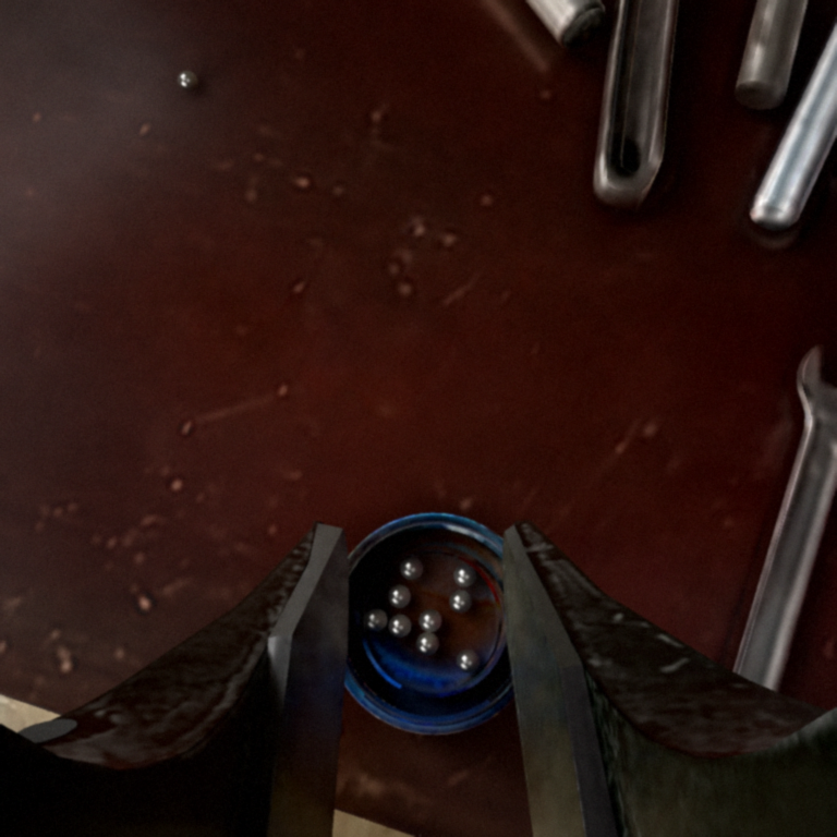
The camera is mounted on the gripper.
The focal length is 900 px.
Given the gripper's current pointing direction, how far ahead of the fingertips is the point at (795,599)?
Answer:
0.5 inches
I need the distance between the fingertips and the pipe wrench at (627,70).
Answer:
4.8 inches
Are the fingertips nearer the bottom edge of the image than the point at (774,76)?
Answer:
yes
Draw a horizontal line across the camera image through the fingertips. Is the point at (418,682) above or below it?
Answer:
below
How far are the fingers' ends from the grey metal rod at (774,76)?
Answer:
5.4 inches
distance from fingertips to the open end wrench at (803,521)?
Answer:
3.8 inches
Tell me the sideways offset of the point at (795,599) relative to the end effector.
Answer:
right by 3.1 inches
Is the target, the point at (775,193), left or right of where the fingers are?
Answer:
right
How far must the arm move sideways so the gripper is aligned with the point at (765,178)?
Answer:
right by 3.1 inches
